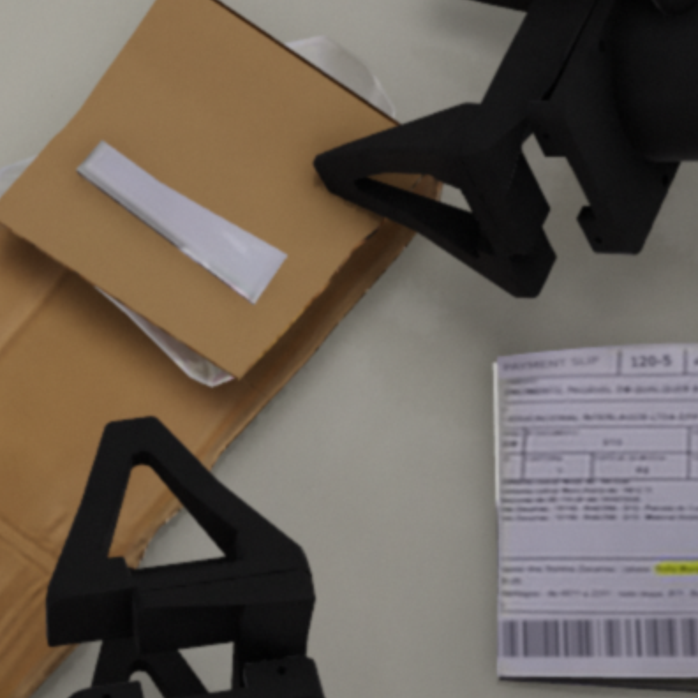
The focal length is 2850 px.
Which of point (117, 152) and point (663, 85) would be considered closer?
point (663, 85)

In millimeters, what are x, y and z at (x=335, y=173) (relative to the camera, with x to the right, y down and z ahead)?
(-4, -55, 890)

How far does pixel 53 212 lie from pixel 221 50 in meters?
0.076

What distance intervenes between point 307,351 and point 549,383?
3.13 inches

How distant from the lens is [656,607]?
899mm

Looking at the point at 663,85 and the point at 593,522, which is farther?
the point at 593,522

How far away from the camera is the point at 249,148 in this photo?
0.908m

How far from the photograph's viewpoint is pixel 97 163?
90.5 centimetres

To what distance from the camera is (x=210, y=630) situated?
2.396 ft

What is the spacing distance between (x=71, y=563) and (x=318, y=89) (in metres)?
0.237

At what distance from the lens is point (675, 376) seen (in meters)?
0.917

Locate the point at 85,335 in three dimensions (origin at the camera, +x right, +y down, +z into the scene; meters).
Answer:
(-0.085, -0.004, 0.927)

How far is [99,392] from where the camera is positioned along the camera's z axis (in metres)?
0.922

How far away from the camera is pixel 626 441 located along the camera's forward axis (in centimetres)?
91.4

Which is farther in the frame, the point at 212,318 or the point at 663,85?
the point at 212,318

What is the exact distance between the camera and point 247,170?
90.6cm

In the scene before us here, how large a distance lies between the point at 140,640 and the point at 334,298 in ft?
0.773
